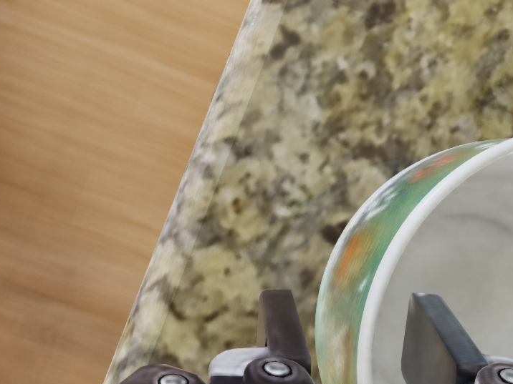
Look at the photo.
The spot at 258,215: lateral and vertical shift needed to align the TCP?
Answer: 17 millimeters to the left; 0 millimeters up
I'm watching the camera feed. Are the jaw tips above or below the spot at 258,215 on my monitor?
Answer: below
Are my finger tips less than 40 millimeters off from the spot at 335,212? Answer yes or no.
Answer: no
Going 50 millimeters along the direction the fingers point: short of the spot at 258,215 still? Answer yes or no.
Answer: yes
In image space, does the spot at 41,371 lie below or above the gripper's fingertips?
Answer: below
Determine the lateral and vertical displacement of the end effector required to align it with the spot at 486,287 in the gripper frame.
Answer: 66 millimeters to the right; 25 millimeters down
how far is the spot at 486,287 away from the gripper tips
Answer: 108 millimeters
